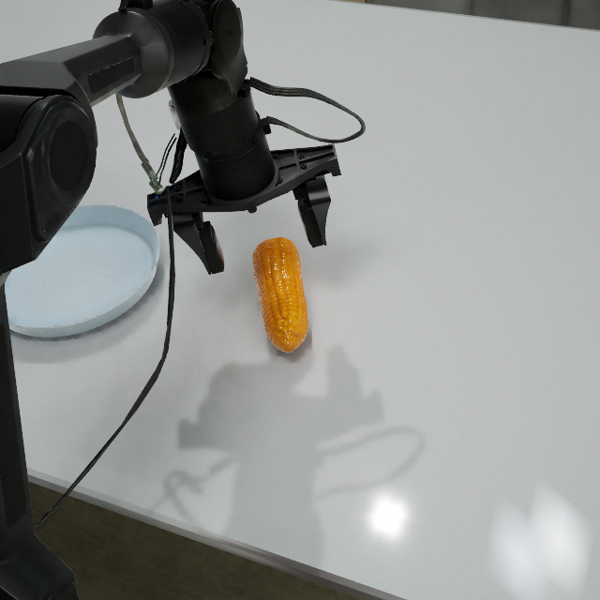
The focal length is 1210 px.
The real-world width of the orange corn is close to 4.2 cm.
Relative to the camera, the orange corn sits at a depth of 102.9 cm.
